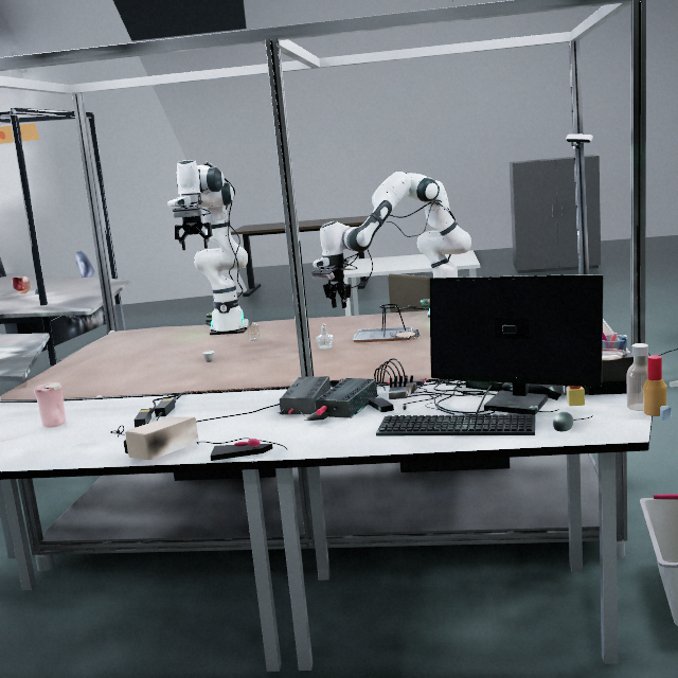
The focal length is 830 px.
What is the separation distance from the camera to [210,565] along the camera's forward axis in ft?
10.75

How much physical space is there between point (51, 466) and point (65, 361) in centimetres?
136.3

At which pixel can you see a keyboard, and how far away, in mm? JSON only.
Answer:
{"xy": [500, 428], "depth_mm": 2361}

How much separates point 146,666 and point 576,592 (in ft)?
4.78

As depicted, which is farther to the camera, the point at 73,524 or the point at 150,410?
the point at 73,524

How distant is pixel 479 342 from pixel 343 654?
1.07m

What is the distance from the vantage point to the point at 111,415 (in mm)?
2874

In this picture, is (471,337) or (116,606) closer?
(471,337)

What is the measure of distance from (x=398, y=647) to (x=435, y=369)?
89.2cm

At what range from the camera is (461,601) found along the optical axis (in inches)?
112.75

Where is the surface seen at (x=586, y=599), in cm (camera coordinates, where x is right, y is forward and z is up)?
(83.7, 280.8, -88.0)

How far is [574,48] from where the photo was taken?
12.130 ft

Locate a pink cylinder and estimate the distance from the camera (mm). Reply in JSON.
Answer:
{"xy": [50, 408], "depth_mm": 2776}

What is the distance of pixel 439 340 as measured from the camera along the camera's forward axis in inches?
103.55

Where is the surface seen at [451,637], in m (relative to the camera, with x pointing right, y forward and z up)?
(0.362, 2.664, -0.957)

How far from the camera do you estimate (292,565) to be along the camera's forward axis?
2479 millimetres

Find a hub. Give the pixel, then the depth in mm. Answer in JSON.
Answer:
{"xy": [397, 389], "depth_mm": 2795}

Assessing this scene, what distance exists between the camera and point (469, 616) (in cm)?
277.1

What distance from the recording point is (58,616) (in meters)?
3.00
